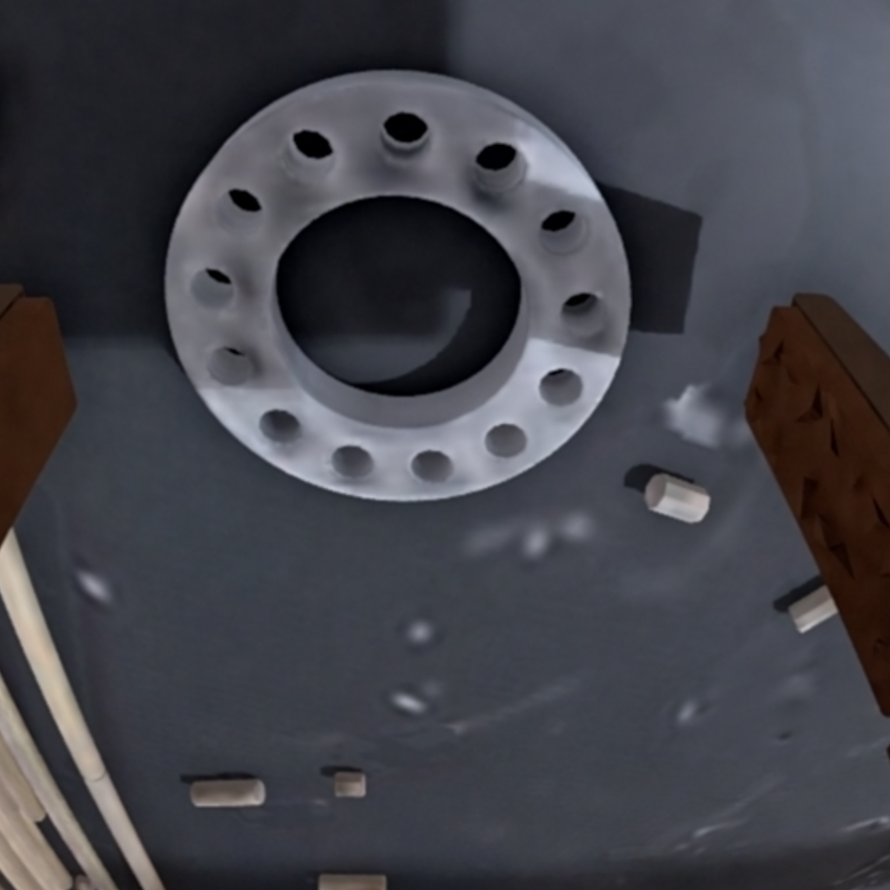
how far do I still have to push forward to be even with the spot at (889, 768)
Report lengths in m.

about 0.012 m

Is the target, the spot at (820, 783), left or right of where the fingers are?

right

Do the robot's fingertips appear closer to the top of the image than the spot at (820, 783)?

yes

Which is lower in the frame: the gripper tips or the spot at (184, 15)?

the gripper tips

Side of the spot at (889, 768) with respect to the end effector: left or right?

right

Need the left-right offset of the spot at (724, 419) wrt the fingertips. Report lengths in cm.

right by 3.6 cm

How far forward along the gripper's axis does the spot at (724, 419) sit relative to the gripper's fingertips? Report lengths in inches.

about 0.5 in

